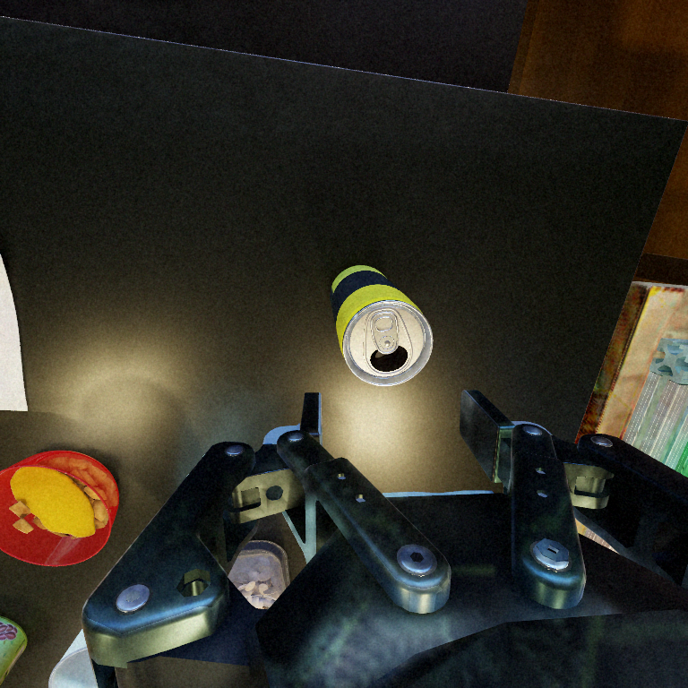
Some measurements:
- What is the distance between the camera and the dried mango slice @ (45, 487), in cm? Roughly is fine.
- 37 centimeters
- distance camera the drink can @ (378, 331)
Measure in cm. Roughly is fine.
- 22 centimeters
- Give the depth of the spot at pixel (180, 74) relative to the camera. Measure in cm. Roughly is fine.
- 29 centimeters
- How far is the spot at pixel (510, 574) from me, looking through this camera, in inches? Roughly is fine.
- 3 inches
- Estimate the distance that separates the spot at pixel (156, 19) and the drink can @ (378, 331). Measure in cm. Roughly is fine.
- 58 centimeters
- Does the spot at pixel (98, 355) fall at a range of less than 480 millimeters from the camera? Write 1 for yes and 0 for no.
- 1
